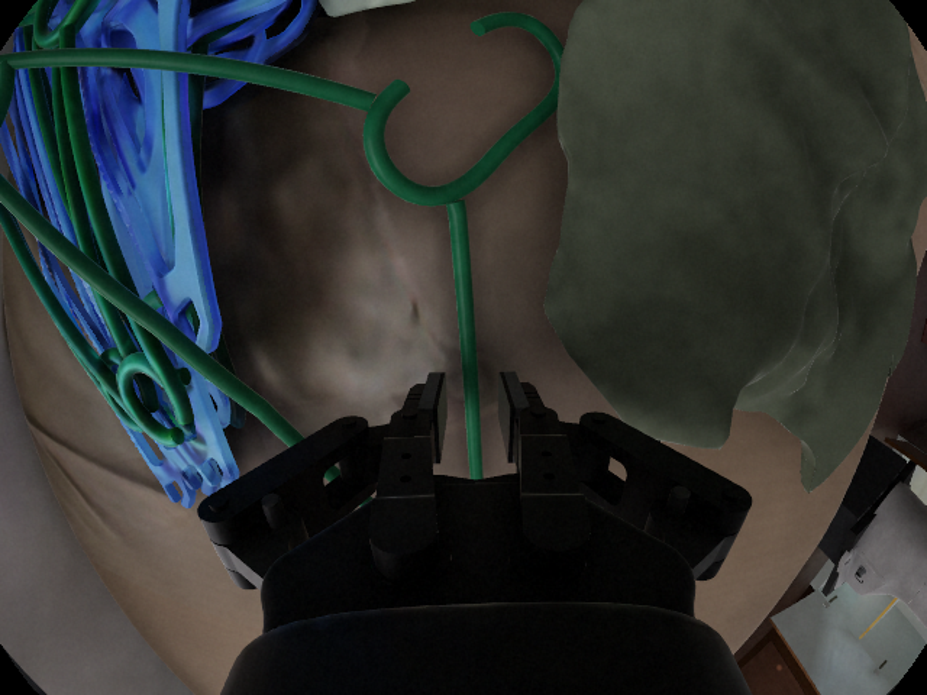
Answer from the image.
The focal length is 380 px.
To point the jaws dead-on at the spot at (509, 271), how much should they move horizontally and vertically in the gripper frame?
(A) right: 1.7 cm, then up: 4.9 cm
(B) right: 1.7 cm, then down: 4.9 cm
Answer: (A) right: 1.7 cm, then up: 4.9 cm
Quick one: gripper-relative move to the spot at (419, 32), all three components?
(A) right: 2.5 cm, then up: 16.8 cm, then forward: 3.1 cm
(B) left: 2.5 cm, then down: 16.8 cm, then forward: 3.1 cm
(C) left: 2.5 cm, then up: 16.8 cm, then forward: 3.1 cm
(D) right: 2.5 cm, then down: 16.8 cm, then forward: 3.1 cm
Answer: (C) left: 2.5 cm, then up: 16.8 cm, then forward: 3.1 cm
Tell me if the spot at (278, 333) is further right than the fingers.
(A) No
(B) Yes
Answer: (A) No
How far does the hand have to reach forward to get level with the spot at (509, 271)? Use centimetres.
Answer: 2.8 cm
